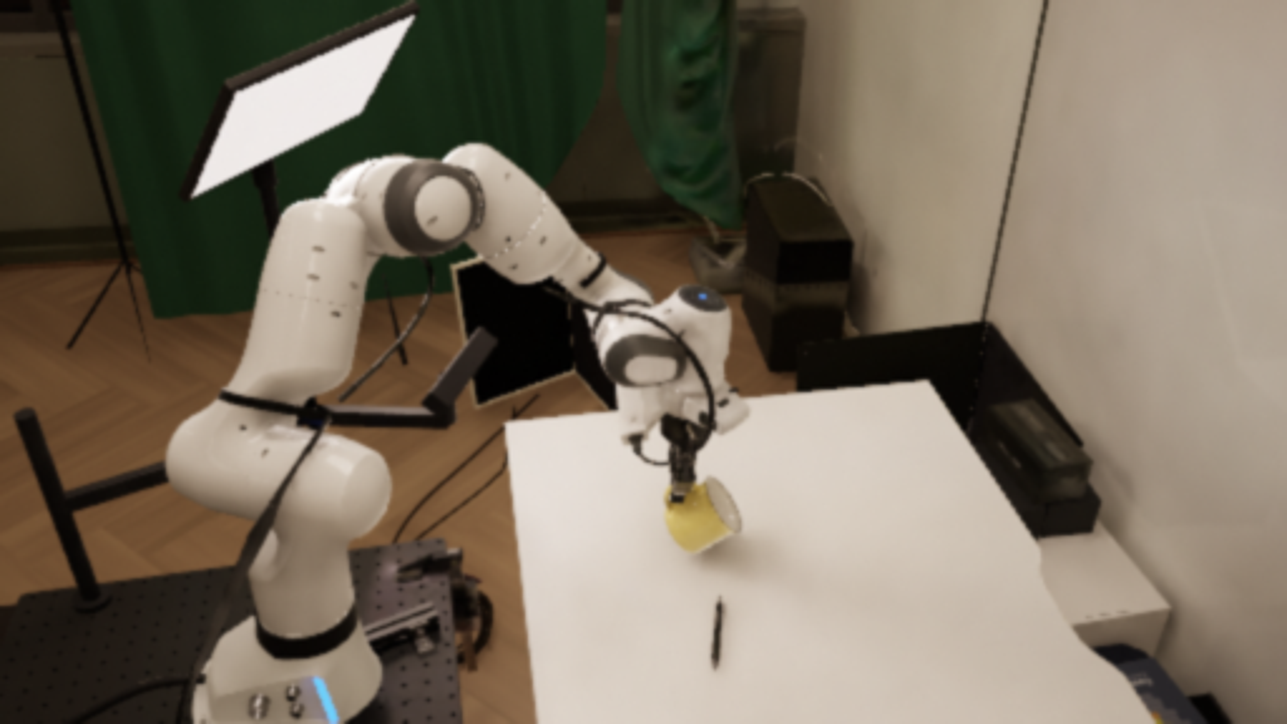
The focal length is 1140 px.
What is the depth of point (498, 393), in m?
3.319
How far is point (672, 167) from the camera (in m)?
3.385
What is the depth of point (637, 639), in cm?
161.5
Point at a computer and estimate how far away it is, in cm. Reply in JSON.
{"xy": [800, 255], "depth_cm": 322.7}
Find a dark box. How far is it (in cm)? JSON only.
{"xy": [1034, 461], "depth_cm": 200.2}
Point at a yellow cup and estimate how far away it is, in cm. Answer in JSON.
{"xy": [700, 511], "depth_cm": 169.7}
